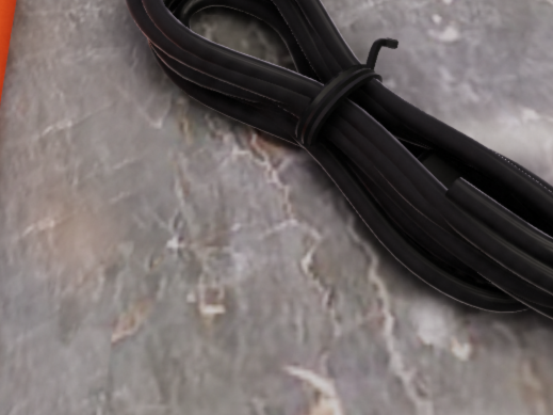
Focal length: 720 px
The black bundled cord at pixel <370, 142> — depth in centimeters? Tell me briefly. Close to 12.8 centimetres.
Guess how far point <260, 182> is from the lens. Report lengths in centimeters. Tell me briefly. Depth: 14.0 centimetres.
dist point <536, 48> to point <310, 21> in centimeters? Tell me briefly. That's roughly 4.7 centimetres.
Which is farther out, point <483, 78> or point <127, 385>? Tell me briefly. Farther: point <483, 78>
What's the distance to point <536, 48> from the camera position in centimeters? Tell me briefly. It's roughly 15.3 centimetres from the lens.
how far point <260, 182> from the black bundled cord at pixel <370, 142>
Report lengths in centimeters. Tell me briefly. About 2.4 centimetres, straight-line.
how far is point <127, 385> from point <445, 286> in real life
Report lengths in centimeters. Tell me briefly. Straight line: 5.6 centimetres.
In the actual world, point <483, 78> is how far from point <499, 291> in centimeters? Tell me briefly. 5.0 centimetres
